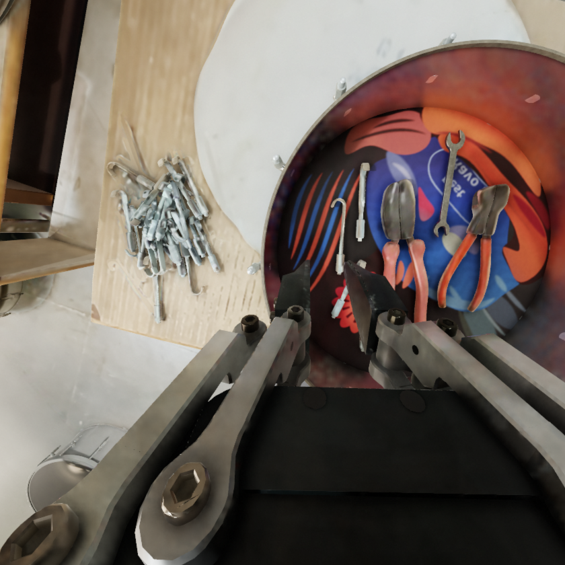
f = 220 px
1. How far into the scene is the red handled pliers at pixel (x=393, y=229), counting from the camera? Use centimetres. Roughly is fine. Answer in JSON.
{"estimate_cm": 22}
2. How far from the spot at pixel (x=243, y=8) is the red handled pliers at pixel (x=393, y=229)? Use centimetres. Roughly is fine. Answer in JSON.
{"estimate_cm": 27}
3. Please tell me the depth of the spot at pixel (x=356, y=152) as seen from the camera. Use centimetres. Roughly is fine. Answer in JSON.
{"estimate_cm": 22}
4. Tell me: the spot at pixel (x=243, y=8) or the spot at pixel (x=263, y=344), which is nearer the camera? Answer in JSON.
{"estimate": "spot at pixel (x=263, y=344)"}
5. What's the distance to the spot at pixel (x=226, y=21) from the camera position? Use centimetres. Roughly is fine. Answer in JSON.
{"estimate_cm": 20}
